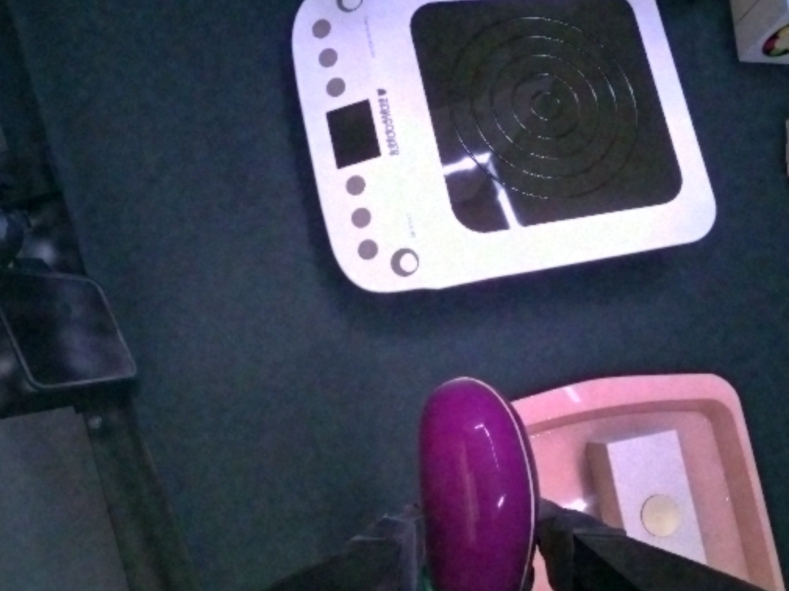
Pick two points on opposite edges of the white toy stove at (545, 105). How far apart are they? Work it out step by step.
Real span ≈ 18.2 cm
Edges: (309, 149), (679, 81)
Apparent span = √((679 − 309)² + (149 − 81)²) = 376 px
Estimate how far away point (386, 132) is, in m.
0.205
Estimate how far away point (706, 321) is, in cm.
25.5
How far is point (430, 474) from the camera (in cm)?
12.1
